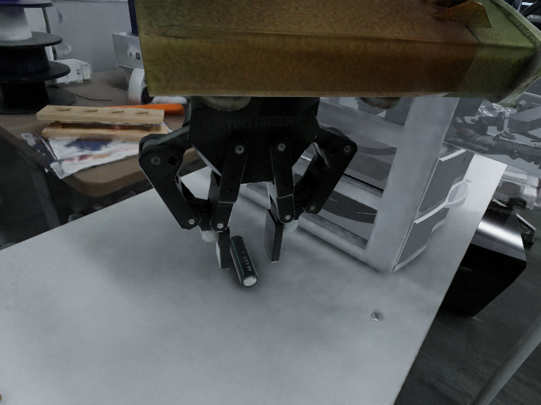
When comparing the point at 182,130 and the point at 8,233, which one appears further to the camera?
the point at 8,233

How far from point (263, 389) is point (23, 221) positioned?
3.853ft

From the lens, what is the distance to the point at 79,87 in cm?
90.7

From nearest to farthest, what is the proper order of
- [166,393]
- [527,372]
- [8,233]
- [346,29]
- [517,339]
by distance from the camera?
1. [346,29]
2. [166,393]
3. [8,233]
4. [527,372]
5. [517,339]

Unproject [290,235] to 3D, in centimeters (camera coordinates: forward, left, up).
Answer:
(32.3, -1.9, -3.1)

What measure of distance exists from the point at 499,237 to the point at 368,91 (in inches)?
41.90

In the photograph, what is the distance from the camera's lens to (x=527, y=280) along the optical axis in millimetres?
1555

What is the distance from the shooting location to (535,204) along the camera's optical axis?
3.657 feet

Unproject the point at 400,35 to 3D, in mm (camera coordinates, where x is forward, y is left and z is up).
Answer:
(98, -38, 49)

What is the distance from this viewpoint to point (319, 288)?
0.269 m

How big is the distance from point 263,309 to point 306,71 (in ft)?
0.625

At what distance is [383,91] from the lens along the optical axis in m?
0.110

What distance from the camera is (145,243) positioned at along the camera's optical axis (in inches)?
11.63

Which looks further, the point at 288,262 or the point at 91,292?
the point at 288,262

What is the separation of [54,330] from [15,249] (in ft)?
0.328

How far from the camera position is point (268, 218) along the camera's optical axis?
0.836 ft

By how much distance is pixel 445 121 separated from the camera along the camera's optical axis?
0.705ft
